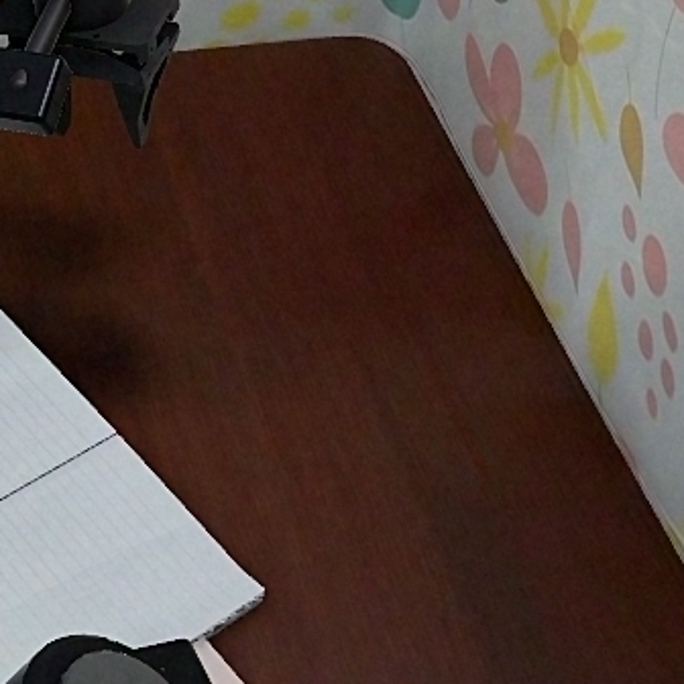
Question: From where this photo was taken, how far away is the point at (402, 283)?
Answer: 45.4 inches.

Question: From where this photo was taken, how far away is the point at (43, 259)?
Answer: 43.5 inches.

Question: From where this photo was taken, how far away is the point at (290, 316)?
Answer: 43.8 inches.

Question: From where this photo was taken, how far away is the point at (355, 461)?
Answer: 41.1 inches.

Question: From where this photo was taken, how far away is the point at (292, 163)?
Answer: 47.7 inches.

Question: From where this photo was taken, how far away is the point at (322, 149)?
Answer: 48.4 inches.

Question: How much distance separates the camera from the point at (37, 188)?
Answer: 45.1 inches.

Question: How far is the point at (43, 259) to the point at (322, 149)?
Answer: 9.6 inches.

